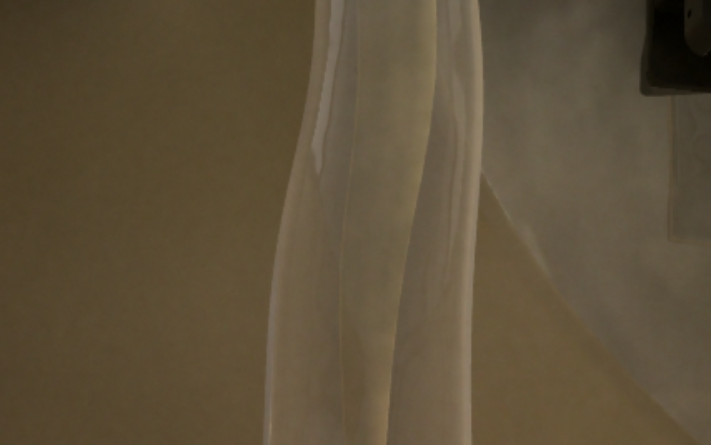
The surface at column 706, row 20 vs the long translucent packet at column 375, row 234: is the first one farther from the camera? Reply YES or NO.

YES.

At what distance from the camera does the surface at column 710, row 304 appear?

326 mm.

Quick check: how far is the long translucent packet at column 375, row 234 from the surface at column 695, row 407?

167 mm.

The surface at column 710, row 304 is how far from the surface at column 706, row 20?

109 mm.

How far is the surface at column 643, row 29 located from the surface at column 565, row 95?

63 mm.

